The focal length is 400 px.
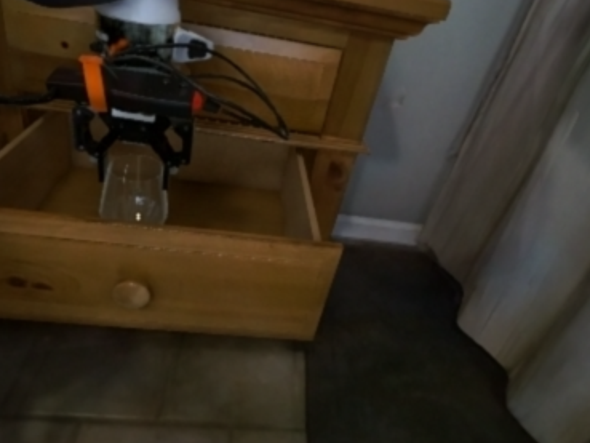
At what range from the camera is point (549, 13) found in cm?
99.5

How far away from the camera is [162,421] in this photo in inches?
34.83

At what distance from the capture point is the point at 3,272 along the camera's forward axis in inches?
19.83

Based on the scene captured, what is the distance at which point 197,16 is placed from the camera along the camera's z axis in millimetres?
583

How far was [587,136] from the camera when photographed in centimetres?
84.0

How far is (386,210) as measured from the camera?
1452 millimetres

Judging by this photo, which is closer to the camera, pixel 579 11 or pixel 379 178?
pixel 579 11

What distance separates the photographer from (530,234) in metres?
0.978

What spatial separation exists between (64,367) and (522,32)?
4.667ft

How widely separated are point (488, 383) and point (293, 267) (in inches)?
34.00

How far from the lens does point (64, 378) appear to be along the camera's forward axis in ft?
2.964

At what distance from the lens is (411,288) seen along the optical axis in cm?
136.2

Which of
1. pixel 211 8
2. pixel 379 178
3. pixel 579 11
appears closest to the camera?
pixel 211 8

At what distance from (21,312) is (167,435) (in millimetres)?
454

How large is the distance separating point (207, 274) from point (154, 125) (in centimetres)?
20.4

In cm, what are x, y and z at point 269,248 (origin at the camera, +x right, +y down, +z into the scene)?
(-3.5, 3.1, 52.4)

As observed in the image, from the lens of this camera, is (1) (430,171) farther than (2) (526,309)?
Yes

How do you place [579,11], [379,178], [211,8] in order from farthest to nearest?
[379,178] → [579,11] → [211,8]

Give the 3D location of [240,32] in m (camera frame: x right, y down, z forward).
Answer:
(-0.088, -0.305, 0.604)

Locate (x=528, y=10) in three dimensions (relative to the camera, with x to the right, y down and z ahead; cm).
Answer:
(62.7, -57.5, 104.2)

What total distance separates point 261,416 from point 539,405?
629 millimetres

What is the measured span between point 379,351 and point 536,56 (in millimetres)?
887
